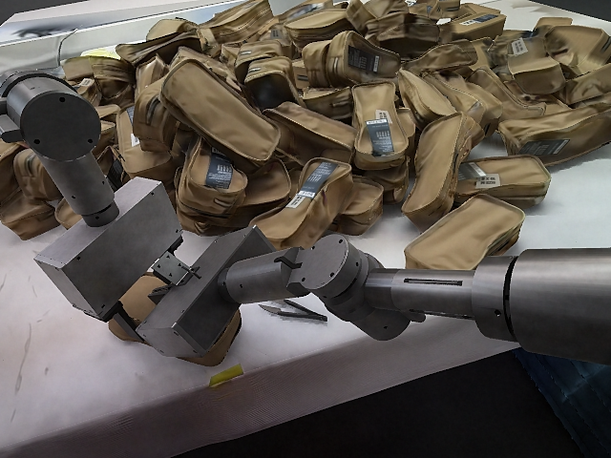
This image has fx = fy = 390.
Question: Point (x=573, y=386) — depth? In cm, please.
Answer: 98.1 centimeters

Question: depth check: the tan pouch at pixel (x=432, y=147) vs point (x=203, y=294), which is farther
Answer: the tan pouch at pixel (x=432, y=147)

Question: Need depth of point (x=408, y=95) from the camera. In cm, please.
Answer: 75.1 centimeters

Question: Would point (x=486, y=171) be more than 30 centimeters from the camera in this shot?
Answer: yes

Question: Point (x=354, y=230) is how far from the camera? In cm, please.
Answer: 64.8 centimeters

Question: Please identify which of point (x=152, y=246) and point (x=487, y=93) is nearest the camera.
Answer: point (x=152, y=246)

